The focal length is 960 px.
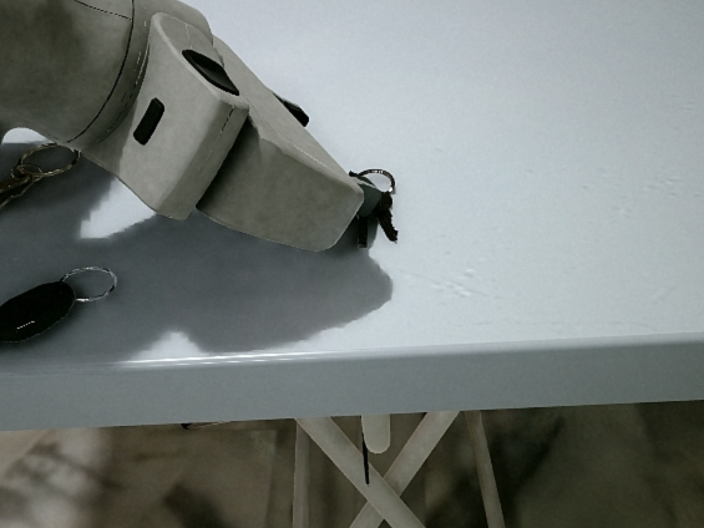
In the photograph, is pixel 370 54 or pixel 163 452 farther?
pixel 163 452

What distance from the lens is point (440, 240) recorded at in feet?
1.70

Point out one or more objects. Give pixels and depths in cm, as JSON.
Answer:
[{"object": "keys", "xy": [18, 189], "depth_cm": 58.2}, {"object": "black headed key", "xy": [5, 320], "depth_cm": 47.6}]

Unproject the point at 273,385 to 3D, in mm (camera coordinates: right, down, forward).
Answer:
(-38, 60, 467)

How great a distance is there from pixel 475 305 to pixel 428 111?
19.4 centimetres

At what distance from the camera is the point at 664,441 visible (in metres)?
1.35

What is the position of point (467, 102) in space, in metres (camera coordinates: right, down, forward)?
(0.076, -0.106, 0.632)

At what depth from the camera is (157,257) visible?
0.53 metres

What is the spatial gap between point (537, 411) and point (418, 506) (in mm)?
243

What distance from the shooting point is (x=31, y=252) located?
1.760 ft

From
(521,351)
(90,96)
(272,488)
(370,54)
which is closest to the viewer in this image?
(90,96)

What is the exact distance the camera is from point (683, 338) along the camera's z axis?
0.45 meters

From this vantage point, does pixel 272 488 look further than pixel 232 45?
Yes

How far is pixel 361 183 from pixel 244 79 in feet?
0.29

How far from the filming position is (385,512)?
818 millimetres

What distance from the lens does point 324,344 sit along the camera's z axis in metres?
0.46

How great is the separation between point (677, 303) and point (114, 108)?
283 mm

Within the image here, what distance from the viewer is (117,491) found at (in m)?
1.34
